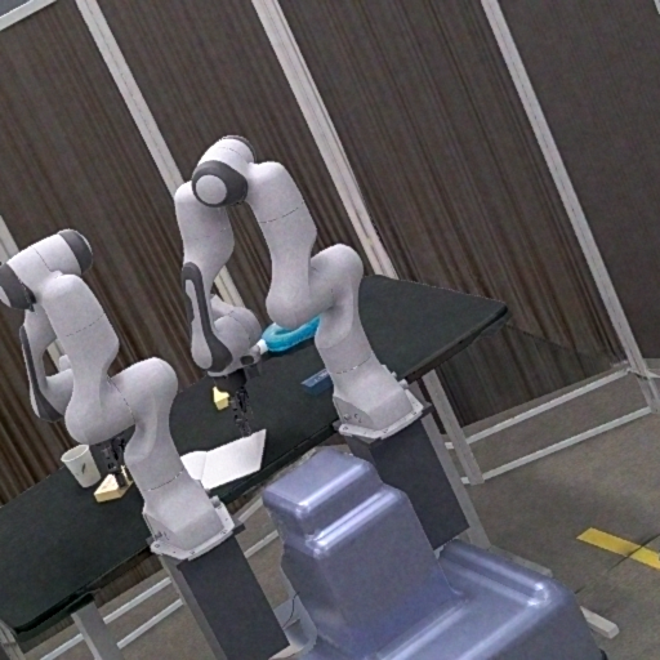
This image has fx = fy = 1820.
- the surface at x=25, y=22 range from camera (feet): 16.2
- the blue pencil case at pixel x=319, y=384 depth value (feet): 14.4
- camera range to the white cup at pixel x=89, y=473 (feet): 14.7
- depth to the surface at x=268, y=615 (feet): 13.2
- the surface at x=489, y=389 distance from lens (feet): 17.0
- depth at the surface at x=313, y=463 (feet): 13.0
